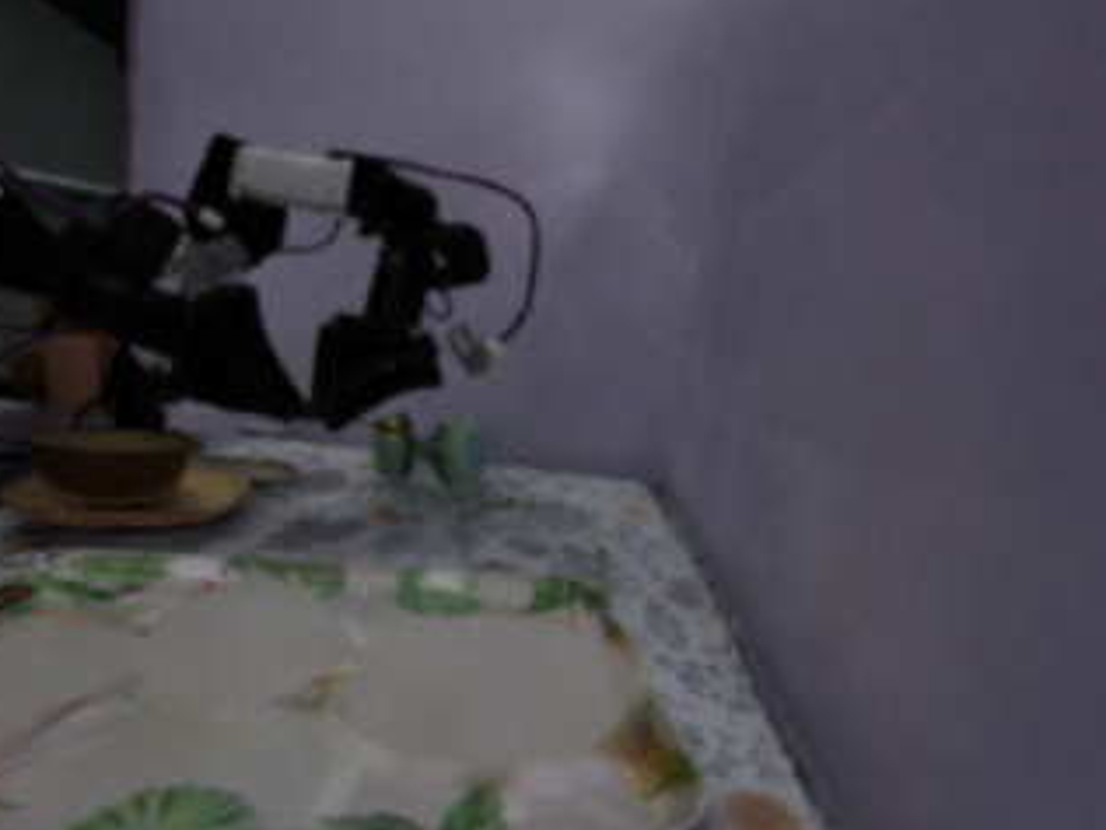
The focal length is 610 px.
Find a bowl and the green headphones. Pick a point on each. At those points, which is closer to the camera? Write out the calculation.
Bowl: pixel (103, 478), depth ≈ 55.0 cm
Green headphones: pixel (463, 464), depth ≈ 89.3 cm
Depths: 55.0 < 89.3
Answer: bowl
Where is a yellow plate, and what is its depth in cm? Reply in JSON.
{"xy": [222, 488], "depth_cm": 69.7}
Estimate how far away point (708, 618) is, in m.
0.555
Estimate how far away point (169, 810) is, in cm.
26.1
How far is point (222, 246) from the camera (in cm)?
49.7
